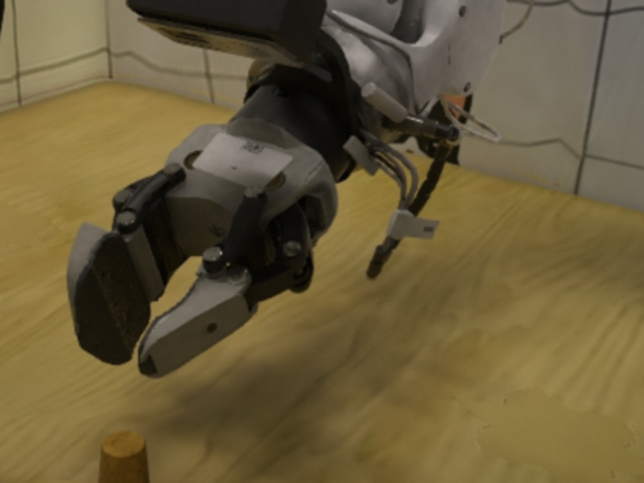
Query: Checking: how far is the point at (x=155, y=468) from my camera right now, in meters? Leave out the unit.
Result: 0.433
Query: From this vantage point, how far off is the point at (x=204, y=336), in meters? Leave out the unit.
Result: 0.385
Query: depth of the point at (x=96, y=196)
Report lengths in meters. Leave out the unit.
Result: 0.703
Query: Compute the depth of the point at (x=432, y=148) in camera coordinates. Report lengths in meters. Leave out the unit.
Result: 0.829
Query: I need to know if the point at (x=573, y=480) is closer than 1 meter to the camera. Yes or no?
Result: yes
